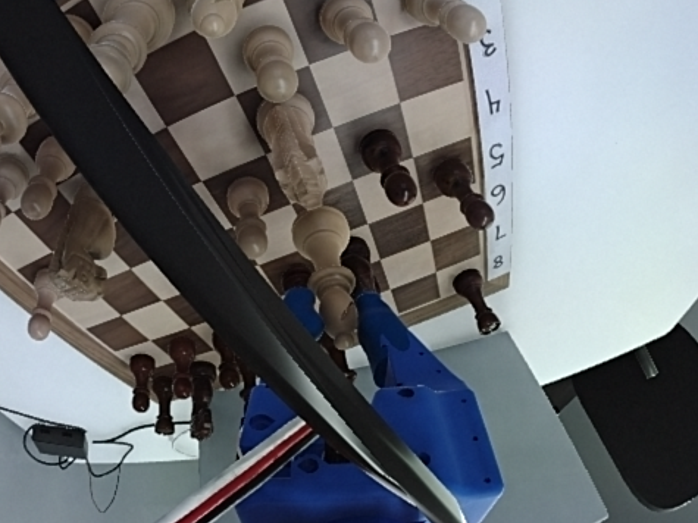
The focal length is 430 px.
the camera and the beige pawn near x=60, y=165 more than 8.3 cm apart?
Answer: Yes.
the camera and the light tan knight near x=72, y=263 more than 9 cm apart?
Answer: Yes.
the camera and the spot at x=566, y=373 more than 160 cm apart?
Answer: No.
the camera and the spot at x=415, y=12 more than 13 cm apart?
Answer: Yes.
the camera and the dark brown pawn near x=180, y=354 more than 20 cm apart?
Answer: Yes.
the camera and the spot at x=334, y=112 more than 15 cm apart?
Answer: Yes.
Range to the spot at x=135, y=450?
Answer: 53.4 cm.
Checking: how far is the light tan knight near x=72, y=263 from the beige pawn near x=60, y=165?
Answer: 5.3 cm.
